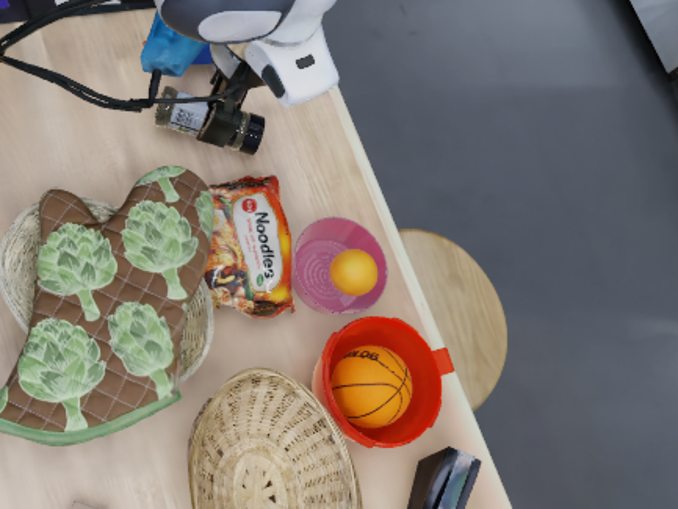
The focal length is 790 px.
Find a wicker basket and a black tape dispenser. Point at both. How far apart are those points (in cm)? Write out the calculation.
Wicker basket: pixel (223, 475), depth ≈ 80.1 cm
Black tape dispenser: pixel (445, 473), depth ≈ 86.3 cm
Offset in the image plane ≈ 23.6 cm
Depth offset = 86.3 − 80.1 = 6.2 cm
Straight-line distance = √(offset in the image plane² + depth offset²) = √(23.6² + 6.2²) = 24.4 cm
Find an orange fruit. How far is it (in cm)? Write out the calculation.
Pixel: (351, 276)
Edges: (329, 272), (376, 272)
Apparent size = 376 − 329 = 47 px
Actual size ≈ 5.5 cm
Depth = focal length × actual size / apparent size = 790 × 5.5 / 47 = 92.4 cm
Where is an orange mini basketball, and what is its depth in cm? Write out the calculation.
Pixel: (385, 382)
Edges: (371, 346), (371, 427)
Apparent size = 427 − 346 = 81 px
Actual size ≈ 8.6 cm
Depth = focal length × actual size / apparent size = 790 × 8.6 / 81 = 83.9 cm
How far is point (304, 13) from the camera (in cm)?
68.1
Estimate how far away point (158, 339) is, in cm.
76.8
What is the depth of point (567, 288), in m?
2.39
